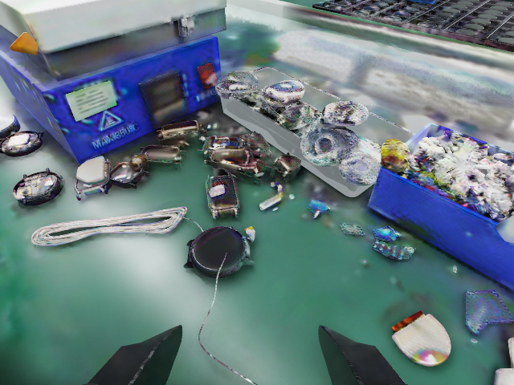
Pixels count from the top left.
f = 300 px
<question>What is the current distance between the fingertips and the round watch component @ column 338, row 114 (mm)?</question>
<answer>258</answer>
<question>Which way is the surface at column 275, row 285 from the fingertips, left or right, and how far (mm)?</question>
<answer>right: 17</answer>
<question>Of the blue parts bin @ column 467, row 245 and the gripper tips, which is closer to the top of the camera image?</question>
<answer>the blue parts bin @ column 467, row 245</answer>
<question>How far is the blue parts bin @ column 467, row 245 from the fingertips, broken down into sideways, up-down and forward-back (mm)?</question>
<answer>right: 164, up: 25, forward: 91</answer>
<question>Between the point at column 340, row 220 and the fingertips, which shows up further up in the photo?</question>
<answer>the point at column 340, row 220</answer>
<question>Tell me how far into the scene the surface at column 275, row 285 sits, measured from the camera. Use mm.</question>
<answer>228</answer>
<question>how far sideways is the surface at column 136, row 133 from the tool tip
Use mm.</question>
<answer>left: 140</answer>
